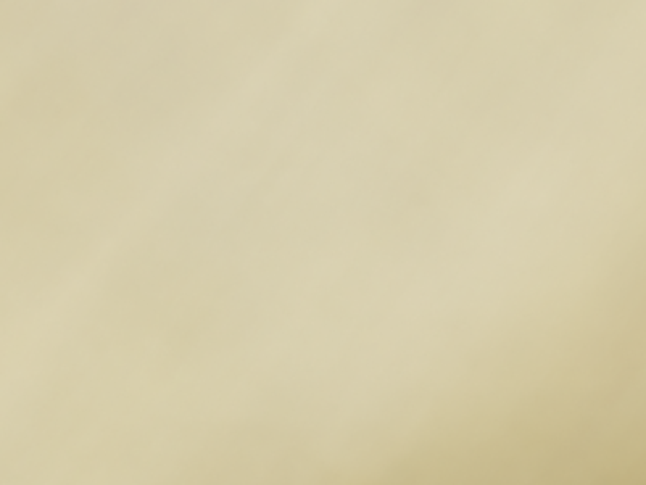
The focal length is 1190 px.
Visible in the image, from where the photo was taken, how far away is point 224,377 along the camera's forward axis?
9.5 cm

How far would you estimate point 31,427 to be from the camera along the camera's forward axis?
0.09m

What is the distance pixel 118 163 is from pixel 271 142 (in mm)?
13

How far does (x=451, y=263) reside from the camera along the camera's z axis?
99mm

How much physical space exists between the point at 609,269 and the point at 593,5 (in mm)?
24

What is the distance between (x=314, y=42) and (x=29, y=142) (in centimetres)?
2.6

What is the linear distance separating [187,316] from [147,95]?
0.064 feet

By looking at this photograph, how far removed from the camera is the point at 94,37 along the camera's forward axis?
102 mm

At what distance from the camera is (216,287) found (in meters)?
0.10

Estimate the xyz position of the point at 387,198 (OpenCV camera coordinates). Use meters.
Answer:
(0.005, -0.004, 0.100)

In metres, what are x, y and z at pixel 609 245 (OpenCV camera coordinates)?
(0.024, 0.000, 0.100)

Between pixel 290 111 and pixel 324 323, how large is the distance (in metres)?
0.02

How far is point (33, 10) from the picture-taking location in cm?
10.3

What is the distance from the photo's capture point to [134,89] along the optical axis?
10.1 cm

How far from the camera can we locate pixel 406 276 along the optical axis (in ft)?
0.32

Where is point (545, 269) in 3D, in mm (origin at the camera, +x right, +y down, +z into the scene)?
(18, 2, 99)

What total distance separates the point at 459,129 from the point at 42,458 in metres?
0.04

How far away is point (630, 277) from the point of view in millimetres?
99
